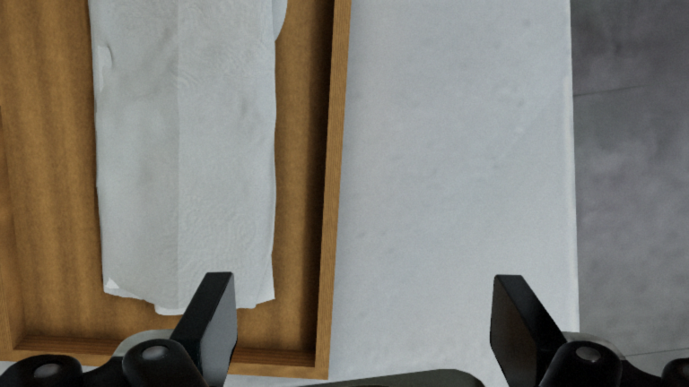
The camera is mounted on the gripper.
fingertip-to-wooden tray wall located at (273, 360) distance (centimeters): 20.3
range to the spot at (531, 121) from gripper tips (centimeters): 19.7
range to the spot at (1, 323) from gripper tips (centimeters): 26.8
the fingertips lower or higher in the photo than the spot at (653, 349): higher
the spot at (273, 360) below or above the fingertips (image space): below
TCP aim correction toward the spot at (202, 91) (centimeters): 7.5 to the left, 3.5 up
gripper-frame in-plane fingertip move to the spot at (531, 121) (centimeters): 9.6 to the right, 1.5 up
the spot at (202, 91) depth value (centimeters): 29.8
